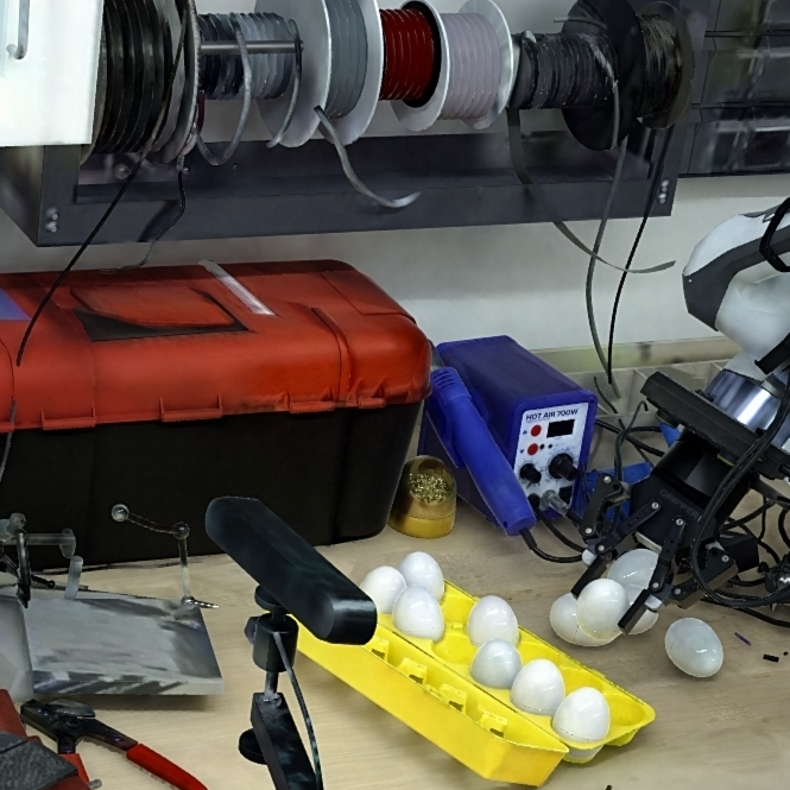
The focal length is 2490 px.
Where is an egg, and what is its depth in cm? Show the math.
Pixel: (419, 606)
Edges: (393, 605), (442, 618)
Apparent size = √((442 - 393)² + (618 - 605)²) = 51 px
True size ≈ 4.4 cm
Depth = focal length · true size / apparent size = 2490 · 4.4 / 51 = 214.8 cm
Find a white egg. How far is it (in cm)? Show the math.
Pixel: (606, 606)
Edges: (591, 637), (612, 579)
Apparent size = √((612 - 591)² + (637 - 579)²) = 62 px
True size ≈ 5.3 cm
Depth = focal length · true size / apparent size = 2490 · 5.3 / 62 = 212.9 cm
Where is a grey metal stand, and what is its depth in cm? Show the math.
Pixel: (84, 662)
Edges: (25, 645), (212, 647)
Apparent size = √((212 - 25)² + (647 - 645)²) = 187 px
True size ≈ 15.8 cm
Depth = focal length · true size / apparent size = 2490 · 15.8 / 187 = 210.4 cm
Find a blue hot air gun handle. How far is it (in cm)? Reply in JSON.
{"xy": [516, 503], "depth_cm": 232.5}
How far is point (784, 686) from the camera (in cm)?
220.7
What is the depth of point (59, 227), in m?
2.221
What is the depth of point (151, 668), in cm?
205.3
